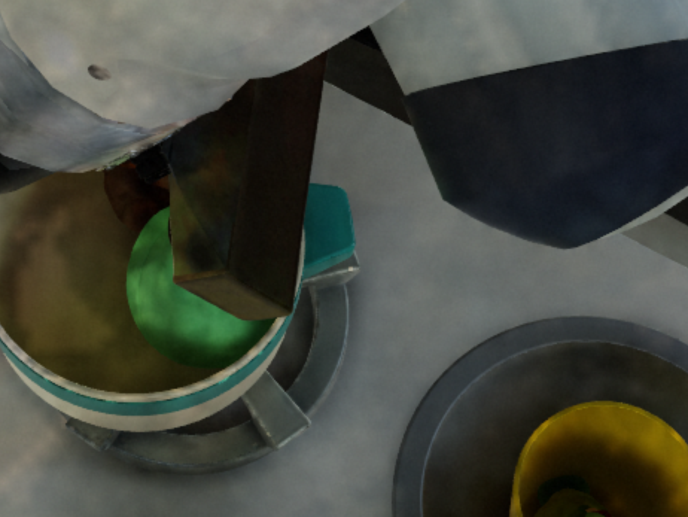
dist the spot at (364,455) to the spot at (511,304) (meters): 0.091
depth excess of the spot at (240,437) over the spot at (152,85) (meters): 0.252
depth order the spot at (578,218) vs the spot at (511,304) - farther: spot at (511,304)
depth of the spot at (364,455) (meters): 0.739
